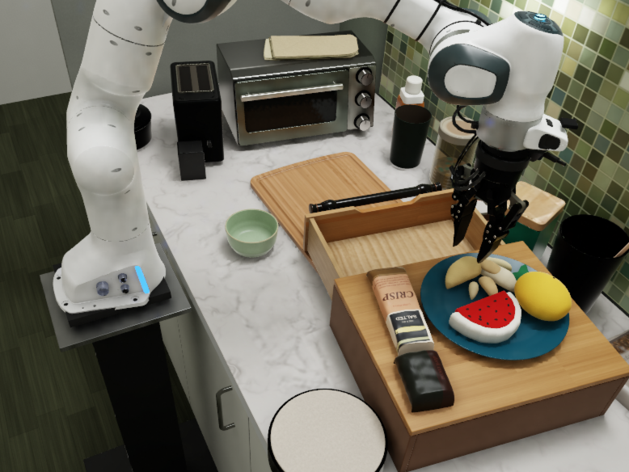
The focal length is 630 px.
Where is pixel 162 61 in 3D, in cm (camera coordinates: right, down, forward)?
(-43.3, -49.6, 182.2)

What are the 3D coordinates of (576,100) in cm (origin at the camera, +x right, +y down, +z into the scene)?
(51.9, -26.6, 127.9)

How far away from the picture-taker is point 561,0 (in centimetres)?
125.7

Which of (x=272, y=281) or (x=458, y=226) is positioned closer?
(x=458, y=226)

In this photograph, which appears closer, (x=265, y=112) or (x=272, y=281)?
(x=272, y=281)

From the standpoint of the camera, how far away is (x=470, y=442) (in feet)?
3.258

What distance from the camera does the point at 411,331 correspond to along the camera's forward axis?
1008mm

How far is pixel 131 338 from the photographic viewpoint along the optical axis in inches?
50.85

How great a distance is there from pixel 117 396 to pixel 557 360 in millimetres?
934

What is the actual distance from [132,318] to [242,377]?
275 millimetres

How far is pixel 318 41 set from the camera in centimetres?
170.4

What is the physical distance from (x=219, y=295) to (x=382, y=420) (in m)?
0.437

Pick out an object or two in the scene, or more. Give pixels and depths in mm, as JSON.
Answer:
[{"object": "wooden drawer box", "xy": [407, 448], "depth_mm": 934}, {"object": "short round cylinder", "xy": [323, 445], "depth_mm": 964}, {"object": "black box", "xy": [191, 166], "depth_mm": 1535}, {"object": "beige folded cloth", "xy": [321, 48], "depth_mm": 1673}, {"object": "beige toy food", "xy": [458, 274], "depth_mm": 1117}, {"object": "silver toaster oven", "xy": [313, 87], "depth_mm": 1619}]

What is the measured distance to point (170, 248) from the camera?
137.0cm

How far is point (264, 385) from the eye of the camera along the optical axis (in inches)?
43.52

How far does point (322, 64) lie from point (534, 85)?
0.838 m

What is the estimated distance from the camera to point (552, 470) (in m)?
1.008

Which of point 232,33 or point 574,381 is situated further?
point 232,33
